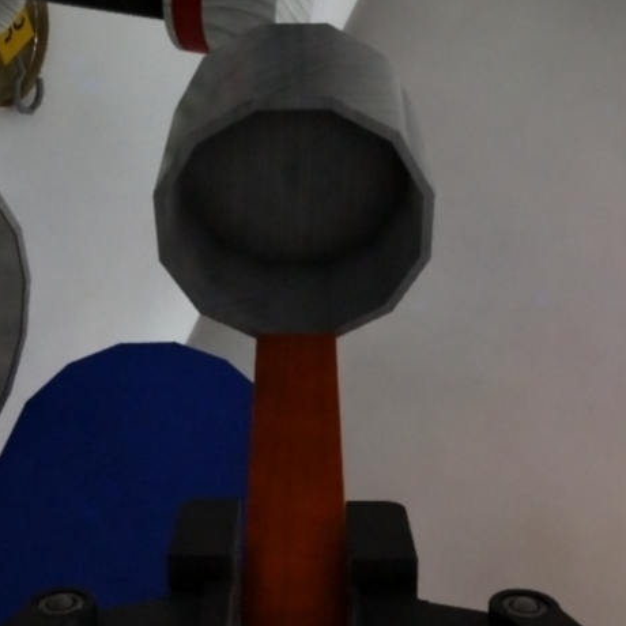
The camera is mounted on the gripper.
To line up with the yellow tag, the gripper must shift left.
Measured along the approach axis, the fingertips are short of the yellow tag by 347 mm.
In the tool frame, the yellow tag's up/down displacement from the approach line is 91 mm up.
